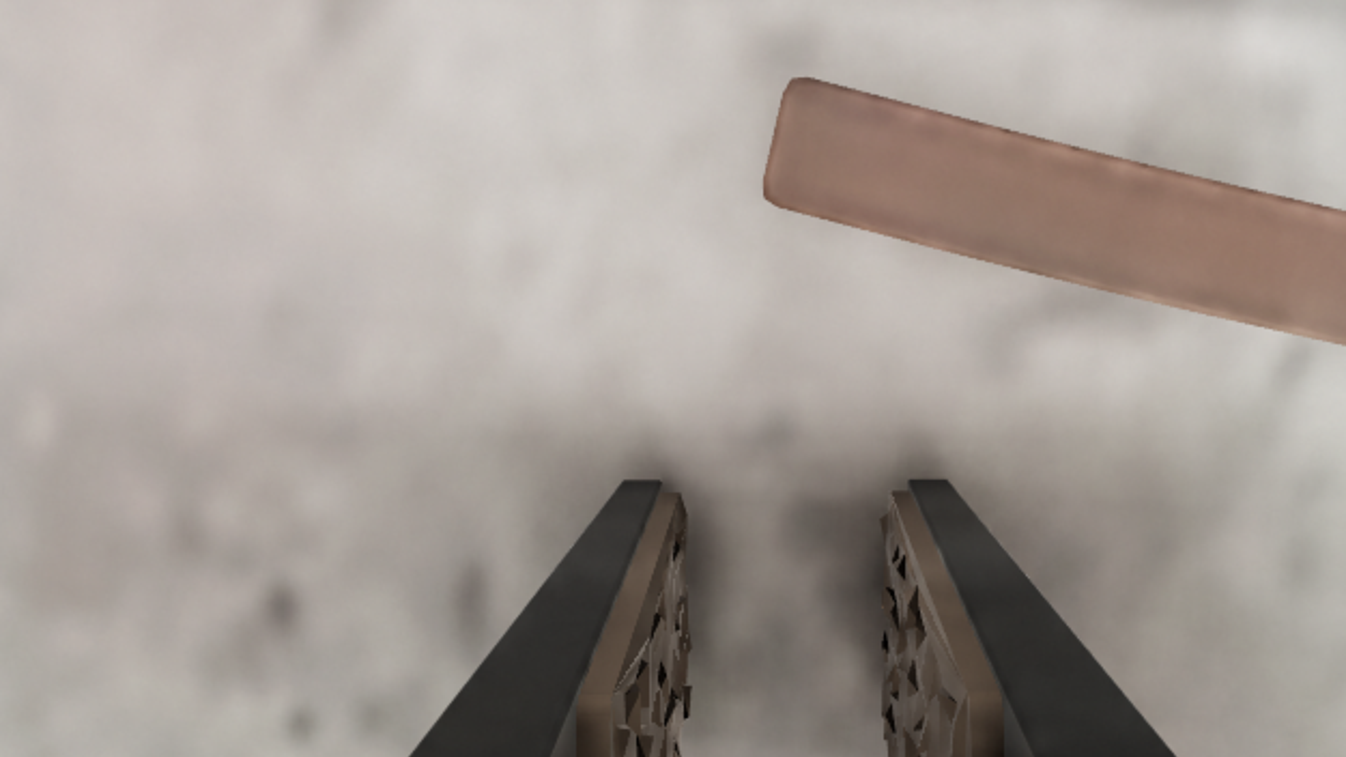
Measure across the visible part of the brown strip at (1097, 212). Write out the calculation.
Actual size ~ 1.3 cm
Endpoints: (1080, 286), (1112, 154)
Apparent size = sqrt((1112 - 1080)**2 + (286 - 154)**2) = 136 px
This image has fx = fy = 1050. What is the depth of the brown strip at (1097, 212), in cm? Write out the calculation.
Distance from the camera = focal length * actual size / apparent size = 1050 * 1.3 / 136 = 10.0 cm
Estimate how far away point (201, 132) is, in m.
0.104
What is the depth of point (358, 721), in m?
0.109
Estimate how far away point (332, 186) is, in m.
0.104
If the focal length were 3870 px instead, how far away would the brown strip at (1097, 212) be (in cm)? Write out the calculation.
Distance from the camera = focal length * actual size / apparent size = 3870 * 1.3 / 136 = 37.0 cm
